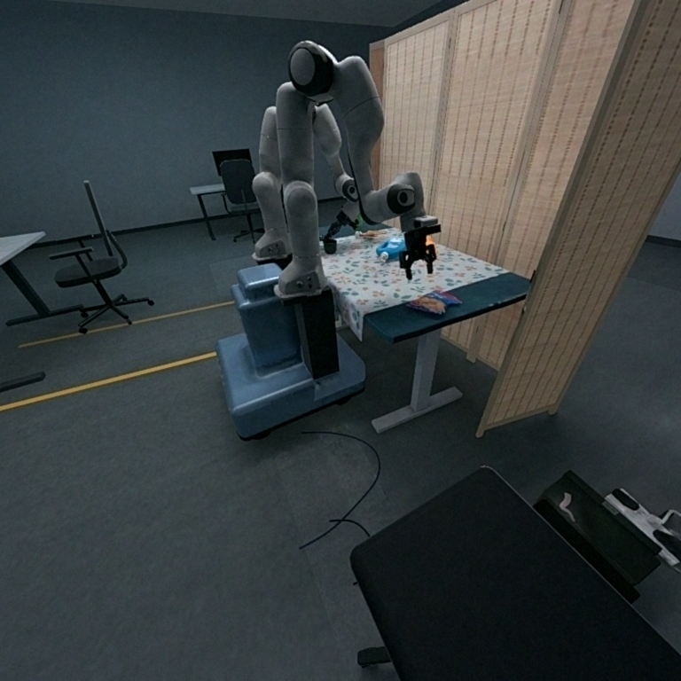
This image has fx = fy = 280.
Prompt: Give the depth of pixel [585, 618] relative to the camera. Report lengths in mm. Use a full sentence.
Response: In camera coordinates, pixel [585, 618] has a depth of 551 millimetres.

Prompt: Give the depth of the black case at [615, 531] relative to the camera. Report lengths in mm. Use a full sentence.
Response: In camera coordinates, the black case at [615, 531] has a depth of 934 millimetres.

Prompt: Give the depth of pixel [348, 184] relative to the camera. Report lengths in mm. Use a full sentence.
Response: In camera coordinates, pixel [348, 184] has a depth of 1403 millimetres.

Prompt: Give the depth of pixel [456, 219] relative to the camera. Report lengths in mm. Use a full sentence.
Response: In camera coordinates, pixel [456, 219] has a depth of 1599 millimetres.

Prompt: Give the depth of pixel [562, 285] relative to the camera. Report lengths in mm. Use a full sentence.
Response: In camera coordinates, pixel [562, 285] has a depth of 998 millimetres.

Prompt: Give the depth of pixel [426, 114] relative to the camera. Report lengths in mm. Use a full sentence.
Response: In camera coordinates, pixel [426, 114] has a depth of 1527 millimetres.

